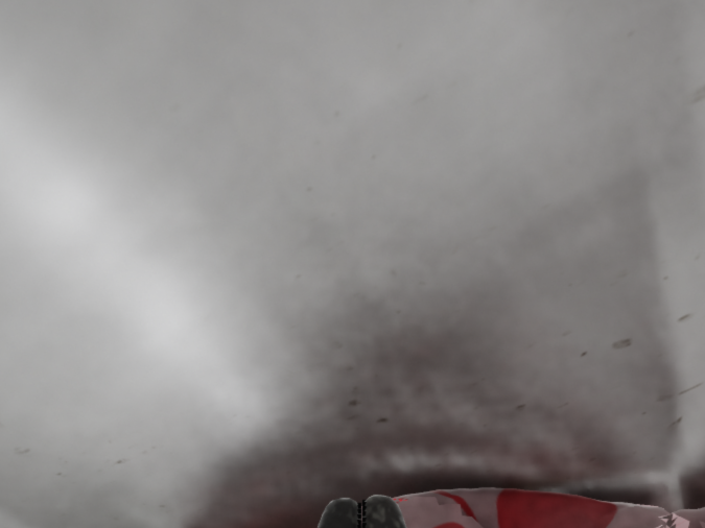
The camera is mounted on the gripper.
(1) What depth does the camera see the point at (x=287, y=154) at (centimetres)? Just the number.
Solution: 15.7
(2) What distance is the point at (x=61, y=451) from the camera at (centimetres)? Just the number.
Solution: 22.2
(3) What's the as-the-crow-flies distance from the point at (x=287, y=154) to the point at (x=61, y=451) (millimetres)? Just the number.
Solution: 146
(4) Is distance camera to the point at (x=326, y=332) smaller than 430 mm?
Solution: Yes
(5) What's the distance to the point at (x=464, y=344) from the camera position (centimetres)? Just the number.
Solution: 20.3
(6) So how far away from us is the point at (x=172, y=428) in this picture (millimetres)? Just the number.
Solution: 218
